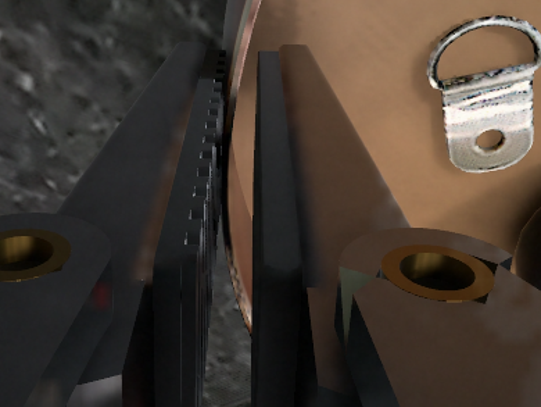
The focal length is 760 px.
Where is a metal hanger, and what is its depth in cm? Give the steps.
Pixel: (511, 117)
Edges: (430, 86), (532, 100)
Size in the image = sqrt((532 - 430)**2 + (100 - 86)**2) = 103 px
Real size ~ 1.7 cm
Distance from the camera = focal length * real size / size in the image = 760 * 1.7 / 103 = 12.5 cm
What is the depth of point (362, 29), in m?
0.120
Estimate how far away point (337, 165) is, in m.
0.067
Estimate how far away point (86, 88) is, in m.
0.162
